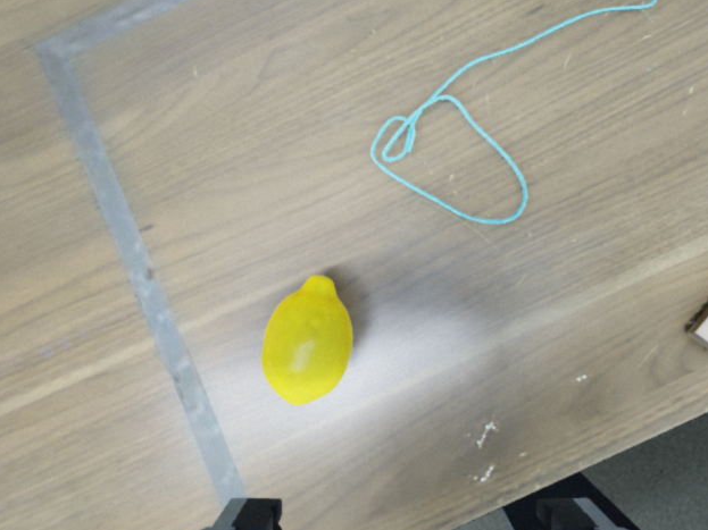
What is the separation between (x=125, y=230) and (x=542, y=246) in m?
0.319

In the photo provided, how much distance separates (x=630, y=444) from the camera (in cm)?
28.5

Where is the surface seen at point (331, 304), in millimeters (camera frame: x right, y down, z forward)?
(-14, 26, 262)

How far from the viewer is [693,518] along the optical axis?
1075mm

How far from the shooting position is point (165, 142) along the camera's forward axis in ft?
1.054

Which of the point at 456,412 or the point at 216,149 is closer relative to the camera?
the point at 456,412

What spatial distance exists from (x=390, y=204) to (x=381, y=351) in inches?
4.39

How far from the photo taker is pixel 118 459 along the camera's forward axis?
0.313 m

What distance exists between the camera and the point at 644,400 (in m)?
0.286

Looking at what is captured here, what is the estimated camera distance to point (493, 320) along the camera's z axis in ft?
0.974

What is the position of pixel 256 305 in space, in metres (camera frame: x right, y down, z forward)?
(-0.074, 0.031, 0.310)

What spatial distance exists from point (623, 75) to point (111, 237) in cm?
41.3

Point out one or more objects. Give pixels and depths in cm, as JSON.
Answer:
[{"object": "toy lemon", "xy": [319, 319], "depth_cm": 25.2}]

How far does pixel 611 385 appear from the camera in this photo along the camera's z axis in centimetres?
28.8

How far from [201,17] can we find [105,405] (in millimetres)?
309

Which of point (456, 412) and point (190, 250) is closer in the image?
point (456, 412)

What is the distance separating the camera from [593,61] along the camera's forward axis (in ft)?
0.983
